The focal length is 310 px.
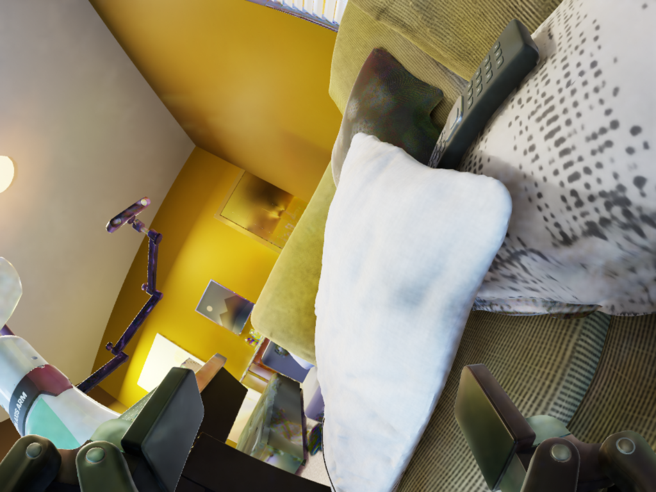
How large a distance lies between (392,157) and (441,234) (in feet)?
0.304

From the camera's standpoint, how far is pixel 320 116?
70.58 inches

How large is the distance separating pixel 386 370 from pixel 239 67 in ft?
6.296

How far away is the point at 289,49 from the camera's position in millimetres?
1269

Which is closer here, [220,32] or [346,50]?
[346,50]

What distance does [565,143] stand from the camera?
118 mm

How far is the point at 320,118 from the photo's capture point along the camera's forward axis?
5.986ft

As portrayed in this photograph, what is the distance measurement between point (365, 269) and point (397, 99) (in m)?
0.500

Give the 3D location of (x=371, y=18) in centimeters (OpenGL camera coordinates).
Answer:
(9.1, 47.6, -53.2)

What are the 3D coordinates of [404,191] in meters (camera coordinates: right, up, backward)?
(0.040, 0.029, -0.160)

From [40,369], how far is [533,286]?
1.891ft

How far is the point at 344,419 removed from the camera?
226 mm

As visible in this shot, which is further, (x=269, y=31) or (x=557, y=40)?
(x=269, y=31)

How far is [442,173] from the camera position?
0.467ft

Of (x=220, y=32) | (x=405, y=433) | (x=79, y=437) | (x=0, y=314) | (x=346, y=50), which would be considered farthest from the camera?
(x=220, y=32)

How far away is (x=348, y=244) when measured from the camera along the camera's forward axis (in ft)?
0.657

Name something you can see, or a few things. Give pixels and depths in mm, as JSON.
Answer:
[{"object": "white pillow", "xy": [406, 210], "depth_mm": 152}, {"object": "black remote control", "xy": [466, 120], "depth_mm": 203}, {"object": "speckled pillow", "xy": [542, 307], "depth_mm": 233}]

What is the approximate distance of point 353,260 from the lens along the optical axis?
7.59 inches
